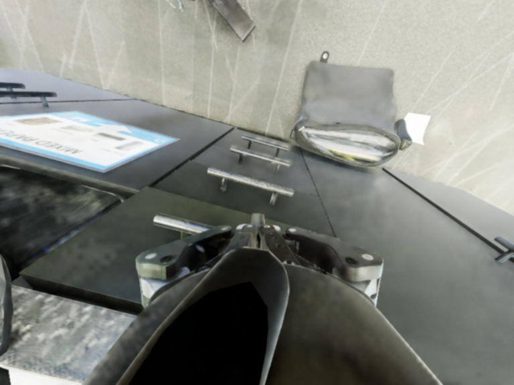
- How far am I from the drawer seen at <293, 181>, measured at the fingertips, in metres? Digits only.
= 0.266
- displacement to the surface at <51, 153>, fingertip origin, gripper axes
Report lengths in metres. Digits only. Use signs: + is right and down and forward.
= (-0.334, -0.080, +0.107)
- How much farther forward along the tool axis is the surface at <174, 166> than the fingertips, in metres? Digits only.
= 0.169
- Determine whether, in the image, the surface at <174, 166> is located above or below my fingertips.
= above
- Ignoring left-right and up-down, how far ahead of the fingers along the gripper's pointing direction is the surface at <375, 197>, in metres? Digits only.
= 0.279
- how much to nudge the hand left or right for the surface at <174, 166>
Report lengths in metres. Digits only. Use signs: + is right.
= -0.167
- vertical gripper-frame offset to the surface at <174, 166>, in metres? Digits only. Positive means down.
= -0.060
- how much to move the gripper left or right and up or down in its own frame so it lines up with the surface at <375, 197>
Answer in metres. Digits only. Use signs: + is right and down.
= (+0.325, +0.025)
